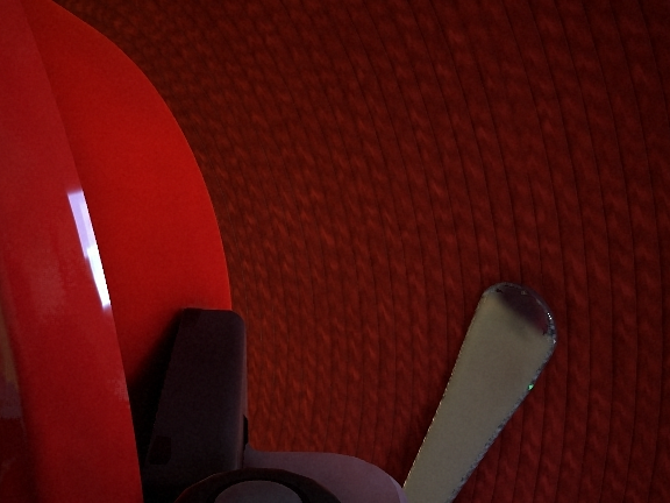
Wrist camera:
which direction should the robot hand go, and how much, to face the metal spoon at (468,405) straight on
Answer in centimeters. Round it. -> Right 5cm / down 3cm.
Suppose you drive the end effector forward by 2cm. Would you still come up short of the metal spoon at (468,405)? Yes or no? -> Yes.
